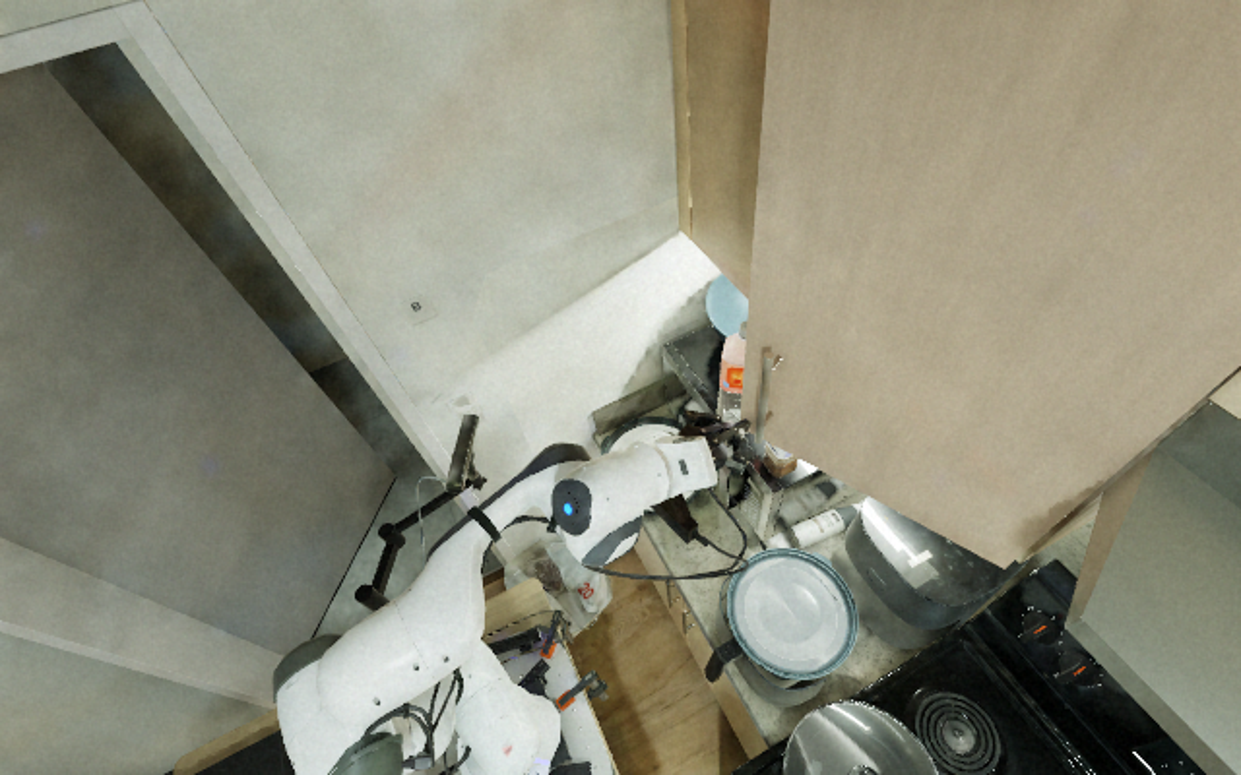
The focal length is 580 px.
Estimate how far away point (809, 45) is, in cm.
46.0
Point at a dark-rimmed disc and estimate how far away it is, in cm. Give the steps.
Pixel: (803, 620)
Edges: (793, 548), (793, 680)
Apparent size = 680 - 548 = 132 px
Real size ~ 25.9 cm
Distance from the camera = focal length * real size / apparent size = 580 * 25.9 / 132 = 113.8 cm
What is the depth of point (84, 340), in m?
1.371
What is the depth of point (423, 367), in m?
1.216
